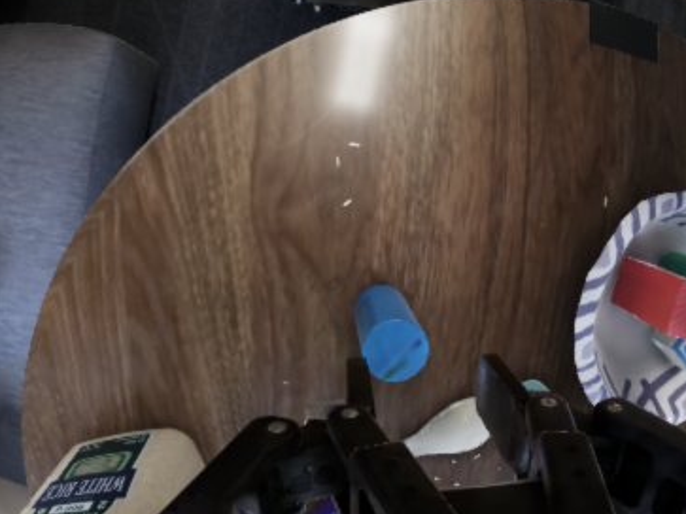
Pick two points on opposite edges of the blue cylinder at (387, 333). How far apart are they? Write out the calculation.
Physical size ≈ 2.7 cm
Opposite edges: (360, 345), (417, 320)
Size in the image = √((417 − 360)² + (345 − 320)²) = 62 px
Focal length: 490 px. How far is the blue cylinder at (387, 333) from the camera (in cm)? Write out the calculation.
Depth = focal length × physical size / size in the image = 490 × 2.7 / 62 = 21.3 cm
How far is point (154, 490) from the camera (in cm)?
22.7
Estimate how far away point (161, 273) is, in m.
0.261
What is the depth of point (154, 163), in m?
0.243
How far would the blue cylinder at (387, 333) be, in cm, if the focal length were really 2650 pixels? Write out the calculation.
Depth = focal length × physical size / size in the image = 2650 × 2.7 / 62 = 115.4 cm
